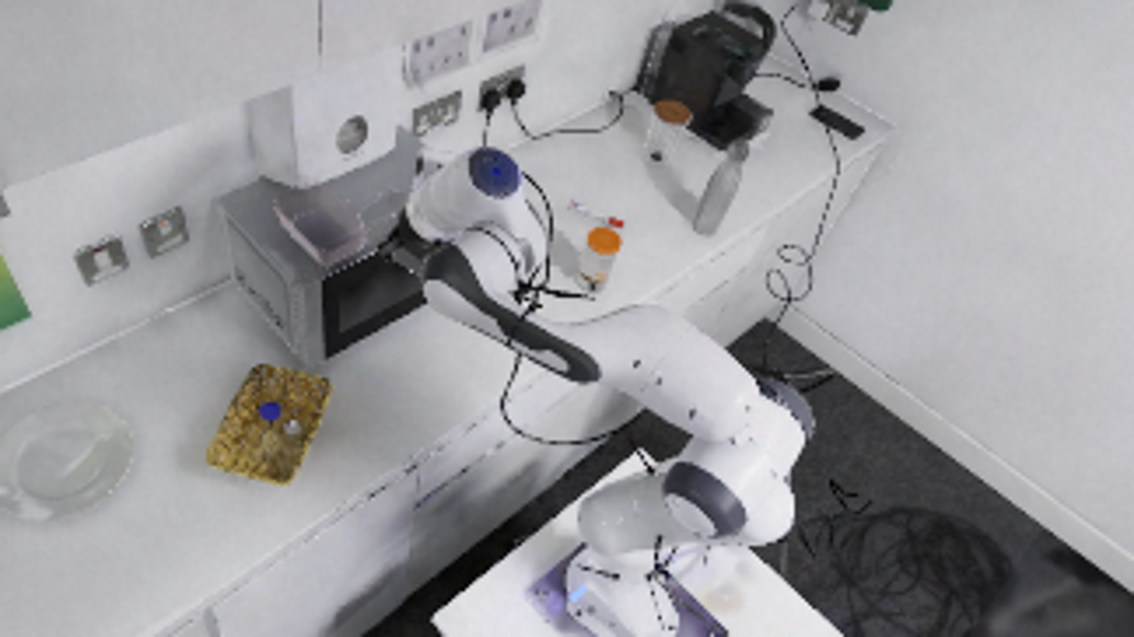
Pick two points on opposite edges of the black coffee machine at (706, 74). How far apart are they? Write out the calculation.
True size ≈ 34.9 cm
Opposite edges: (665, 51), (773, 112)
Size in pixels = √((773 − 665)² + (112 − 51)²) = 124 px
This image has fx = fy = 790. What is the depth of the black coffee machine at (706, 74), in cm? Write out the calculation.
Depth = focal length × true size ÷ size in pixels = 790 × 34.9 ÷ 124 = 222.3 cm
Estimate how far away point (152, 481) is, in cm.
138.4
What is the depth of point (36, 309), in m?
1.41
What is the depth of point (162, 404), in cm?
148.6
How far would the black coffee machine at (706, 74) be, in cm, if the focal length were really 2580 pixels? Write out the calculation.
Depth = focal length × true size ÷ size in pixels = 2580 × 34.9 ÷ 124 = 726.1 cm
